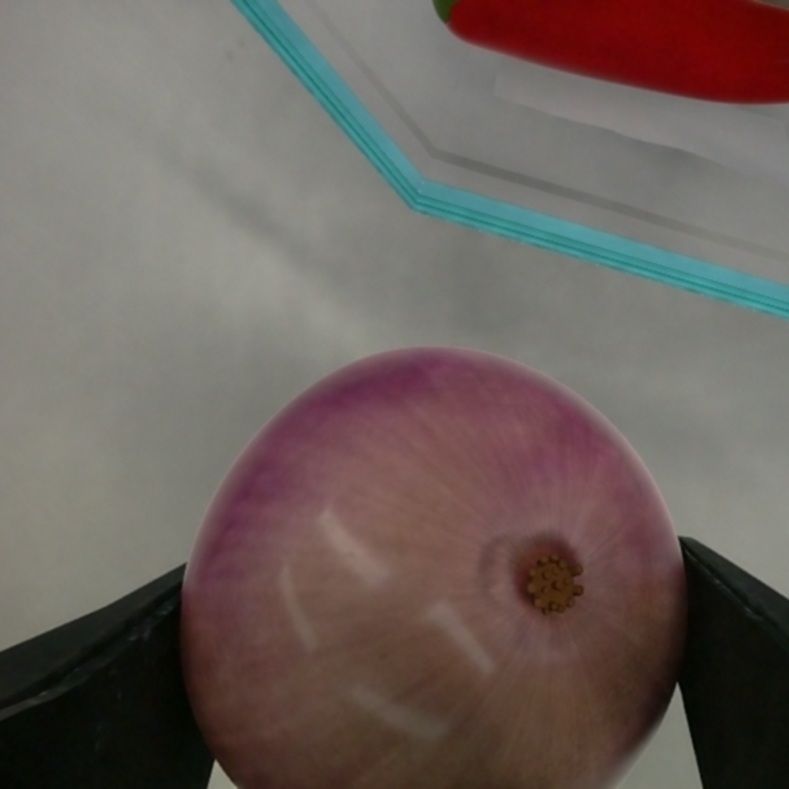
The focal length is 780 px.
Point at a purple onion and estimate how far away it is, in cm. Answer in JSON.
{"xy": [406, 489], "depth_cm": 10.3}
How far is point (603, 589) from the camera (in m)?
0.108
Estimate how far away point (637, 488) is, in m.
0.121
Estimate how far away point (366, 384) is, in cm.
11.5
